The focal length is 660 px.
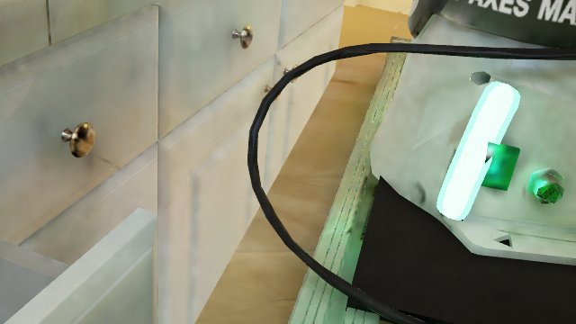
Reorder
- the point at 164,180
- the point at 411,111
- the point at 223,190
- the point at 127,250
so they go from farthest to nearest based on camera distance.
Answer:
the point at 223,190
the point at 164,180
the point at 411,111
the point at 127,250

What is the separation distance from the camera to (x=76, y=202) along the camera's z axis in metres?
0.610

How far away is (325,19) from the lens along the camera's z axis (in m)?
1.196

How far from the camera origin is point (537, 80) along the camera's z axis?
31.2 centimetres

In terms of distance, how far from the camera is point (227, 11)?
0.787 metres

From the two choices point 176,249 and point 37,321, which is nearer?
point 37,321

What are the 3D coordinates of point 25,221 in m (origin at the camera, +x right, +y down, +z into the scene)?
(-0.215, 0.049, 0.536)

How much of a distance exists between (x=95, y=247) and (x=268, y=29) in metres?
0.661

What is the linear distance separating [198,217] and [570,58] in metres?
0.647

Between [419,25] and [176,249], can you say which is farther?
[176,249]

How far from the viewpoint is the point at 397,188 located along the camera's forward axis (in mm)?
373

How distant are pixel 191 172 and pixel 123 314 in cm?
50.6

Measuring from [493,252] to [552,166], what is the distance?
5.3cm

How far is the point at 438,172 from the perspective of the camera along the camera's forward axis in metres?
0.349

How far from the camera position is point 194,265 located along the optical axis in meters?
0.912

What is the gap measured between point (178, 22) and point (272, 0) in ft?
0.849

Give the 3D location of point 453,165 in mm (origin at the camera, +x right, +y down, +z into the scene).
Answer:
(84, 2, 334)

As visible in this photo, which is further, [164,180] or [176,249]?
[176,249]

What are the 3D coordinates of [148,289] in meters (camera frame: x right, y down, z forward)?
(-0.073, 0.067, 0.345)

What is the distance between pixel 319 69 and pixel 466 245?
926 mm

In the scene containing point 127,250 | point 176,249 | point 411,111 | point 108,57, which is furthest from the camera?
point 176,249

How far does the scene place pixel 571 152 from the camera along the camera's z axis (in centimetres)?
32.5

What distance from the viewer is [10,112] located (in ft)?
1.592
